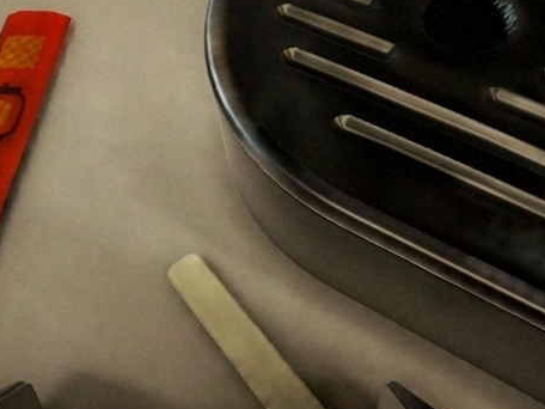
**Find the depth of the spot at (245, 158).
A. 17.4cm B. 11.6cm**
B

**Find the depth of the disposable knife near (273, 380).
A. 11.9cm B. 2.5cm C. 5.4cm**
A

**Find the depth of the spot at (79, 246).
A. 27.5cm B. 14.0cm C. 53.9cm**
B

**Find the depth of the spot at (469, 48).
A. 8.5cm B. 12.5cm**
B

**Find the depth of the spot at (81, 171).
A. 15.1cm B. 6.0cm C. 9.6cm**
A

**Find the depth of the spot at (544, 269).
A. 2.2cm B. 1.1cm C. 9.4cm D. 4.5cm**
C

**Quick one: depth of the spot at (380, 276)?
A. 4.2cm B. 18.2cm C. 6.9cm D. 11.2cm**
D

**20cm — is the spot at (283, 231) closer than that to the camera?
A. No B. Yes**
B

